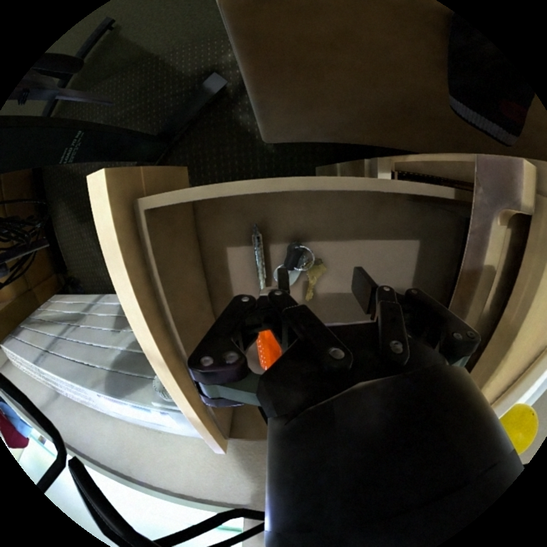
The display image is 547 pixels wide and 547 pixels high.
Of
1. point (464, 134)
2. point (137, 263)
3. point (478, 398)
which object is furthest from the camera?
point (464, 134)

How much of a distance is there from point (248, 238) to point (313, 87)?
191mm

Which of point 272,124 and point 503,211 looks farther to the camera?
point 272,124

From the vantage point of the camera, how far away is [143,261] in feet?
0.46

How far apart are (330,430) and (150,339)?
0.15 metres

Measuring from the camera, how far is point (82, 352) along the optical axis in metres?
0.42

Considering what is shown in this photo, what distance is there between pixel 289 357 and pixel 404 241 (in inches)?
8.66

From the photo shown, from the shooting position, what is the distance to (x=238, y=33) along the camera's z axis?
78 mm

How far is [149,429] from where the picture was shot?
1.193ft

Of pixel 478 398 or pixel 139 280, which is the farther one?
pixel 139 280

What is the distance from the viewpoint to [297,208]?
21.5 cm

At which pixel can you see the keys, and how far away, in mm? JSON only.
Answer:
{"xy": [294, 258], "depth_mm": 226}

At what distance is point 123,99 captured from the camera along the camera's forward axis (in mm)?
528

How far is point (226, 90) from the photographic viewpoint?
55.3 cm

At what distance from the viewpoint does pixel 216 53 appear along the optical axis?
47.9cm

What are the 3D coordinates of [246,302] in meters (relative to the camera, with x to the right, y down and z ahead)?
(-0.014, 0.015, 0.115)

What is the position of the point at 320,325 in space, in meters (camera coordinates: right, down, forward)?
(0.020, 0.022, 0.089)

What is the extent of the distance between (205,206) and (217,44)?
80.5 centimetres
